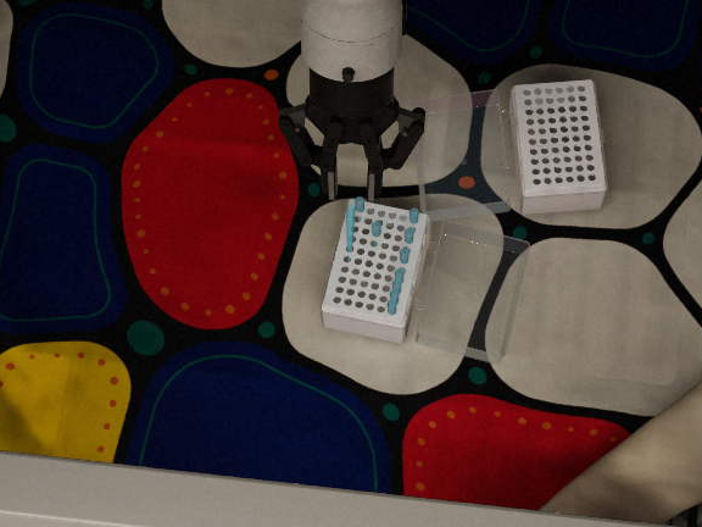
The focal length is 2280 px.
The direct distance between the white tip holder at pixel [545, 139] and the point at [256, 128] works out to 0.29 metres.
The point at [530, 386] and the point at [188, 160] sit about 0.41 metres from each other.
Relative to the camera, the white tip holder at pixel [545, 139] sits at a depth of 2.26 metres.
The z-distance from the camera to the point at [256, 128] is 2.28 metres.
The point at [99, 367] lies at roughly 2.19 metres from the camera.
